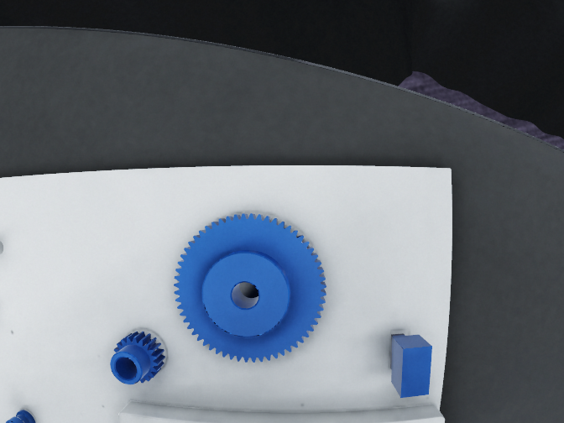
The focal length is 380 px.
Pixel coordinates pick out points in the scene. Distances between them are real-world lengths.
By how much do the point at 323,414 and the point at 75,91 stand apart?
0.203m

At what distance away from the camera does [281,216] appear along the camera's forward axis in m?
0.160

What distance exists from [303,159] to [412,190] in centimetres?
5.0

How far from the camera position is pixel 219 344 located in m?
0.150

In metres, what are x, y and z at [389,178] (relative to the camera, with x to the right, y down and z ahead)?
(0.047, -0.015, 0.159)

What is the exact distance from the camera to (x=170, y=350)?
0.527 ft

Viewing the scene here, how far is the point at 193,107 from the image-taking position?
17.1cm

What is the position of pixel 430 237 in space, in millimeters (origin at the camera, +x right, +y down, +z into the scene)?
(66, 11, 158)

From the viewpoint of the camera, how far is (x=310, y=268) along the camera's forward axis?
0.150m

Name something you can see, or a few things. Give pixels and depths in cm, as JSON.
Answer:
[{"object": "wide blue plug", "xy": [406, 362], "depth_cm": 13.0}, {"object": "large blue disc gear", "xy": [236, 242], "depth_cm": 15.1}]

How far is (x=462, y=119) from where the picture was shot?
0.544 ft

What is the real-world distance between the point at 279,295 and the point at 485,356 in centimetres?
11.3

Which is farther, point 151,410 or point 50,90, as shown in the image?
point 50,90

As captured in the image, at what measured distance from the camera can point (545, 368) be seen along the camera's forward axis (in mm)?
160

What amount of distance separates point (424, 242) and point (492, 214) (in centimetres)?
4.2

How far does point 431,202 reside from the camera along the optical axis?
0.158 metres
